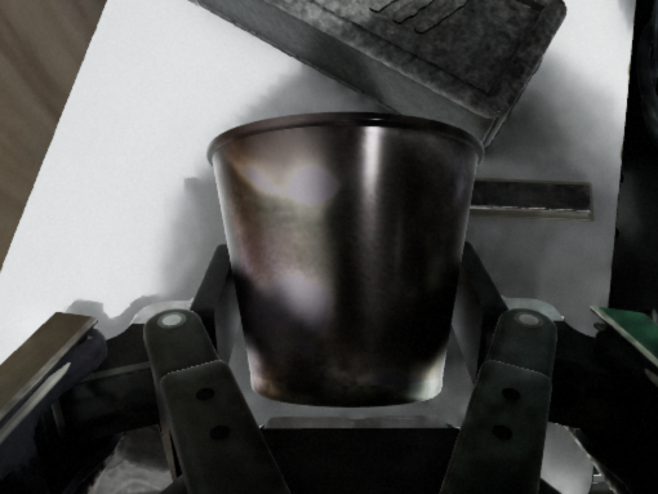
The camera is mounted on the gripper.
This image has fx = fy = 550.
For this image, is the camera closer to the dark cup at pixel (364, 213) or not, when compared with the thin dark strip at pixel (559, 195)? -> Yep.
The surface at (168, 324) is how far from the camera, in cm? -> 11.2 centimetres.
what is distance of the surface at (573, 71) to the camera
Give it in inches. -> 7.8 inches.
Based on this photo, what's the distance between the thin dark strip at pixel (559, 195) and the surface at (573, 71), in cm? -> 5.1 centimetres.
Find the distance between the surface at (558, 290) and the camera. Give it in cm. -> 17.8 centimetres.
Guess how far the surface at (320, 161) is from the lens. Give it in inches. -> 4.5 inches.
